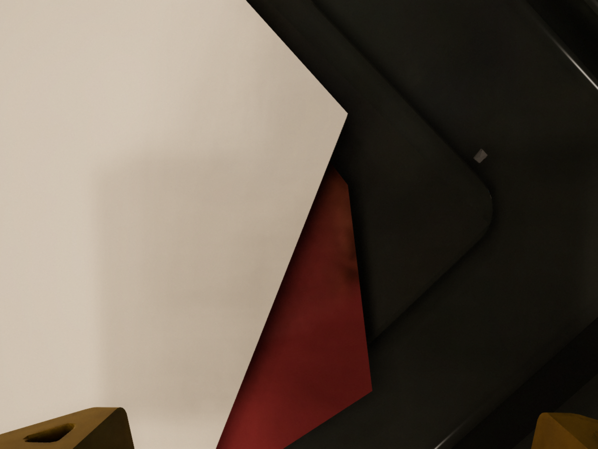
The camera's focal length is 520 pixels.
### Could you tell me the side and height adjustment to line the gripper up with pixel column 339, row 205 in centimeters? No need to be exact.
Right 0 cm, then up 2 cm.

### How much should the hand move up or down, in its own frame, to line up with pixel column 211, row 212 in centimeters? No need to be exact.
Up 2 cm.

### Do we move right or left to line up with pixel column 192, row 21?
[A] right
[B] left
B

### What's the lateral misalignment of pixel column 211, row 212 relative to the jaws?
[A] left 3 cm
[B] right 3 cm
A

